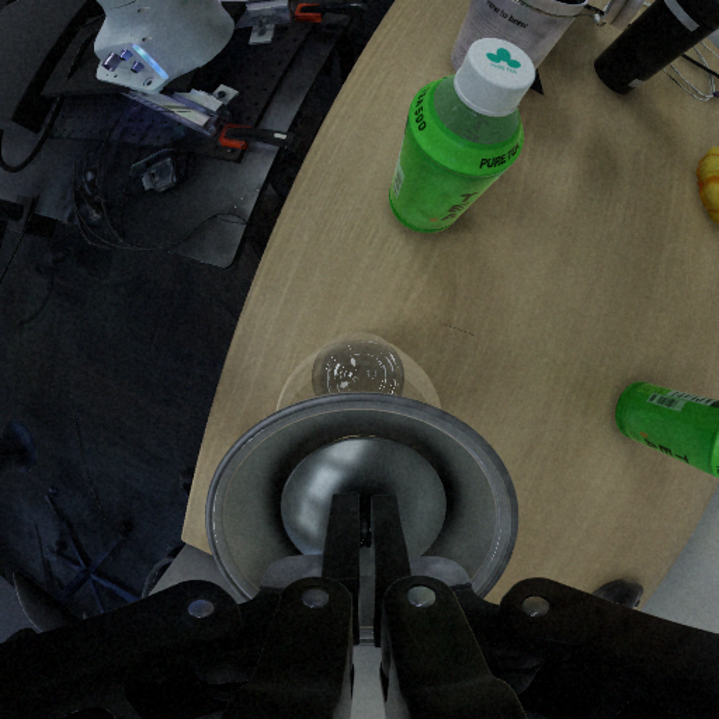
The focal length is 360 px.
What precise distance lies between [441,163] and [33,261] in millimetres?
1845

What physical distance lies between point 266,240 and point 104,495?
1.316m

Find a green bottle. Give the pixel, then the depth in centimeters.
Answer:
(445, 186), 18.6 centimeters

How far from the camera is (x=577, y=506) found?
13.67 inches

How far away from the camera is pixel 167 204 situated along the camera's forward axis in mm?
400

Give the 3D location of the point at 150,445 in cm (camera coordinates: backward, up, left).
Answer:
(-120.4, -33.7, 81.4)

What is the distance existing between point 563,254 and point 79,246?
5.321 feet

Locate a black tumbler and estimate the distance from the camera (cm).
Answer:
[629, 62], 22.2 cm

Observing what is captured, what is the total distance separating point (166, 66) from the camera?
0.288 metres

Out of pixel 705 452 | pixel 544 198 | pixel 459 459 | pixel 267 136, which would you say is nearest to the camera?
pixel 459 459

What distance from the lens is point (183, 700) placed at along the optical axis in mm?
38

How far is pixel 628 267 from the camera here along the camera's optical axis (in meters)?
0.313

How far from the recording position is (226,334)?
1.151 m

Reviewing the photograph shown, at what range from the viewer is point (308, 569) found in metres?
0.063

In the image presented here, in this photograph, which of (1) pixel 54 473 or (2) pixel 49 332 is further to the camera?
(1) pixel 54 473

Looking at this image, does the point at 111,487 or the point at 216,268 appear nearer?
the point at 216,268

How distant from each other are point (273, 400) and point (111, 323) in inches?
47.59

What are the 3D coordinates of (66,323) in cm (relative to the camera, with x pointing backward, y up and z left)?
(-114.6, 15.1, 123.4)

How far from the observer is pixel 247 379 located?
0.330 m
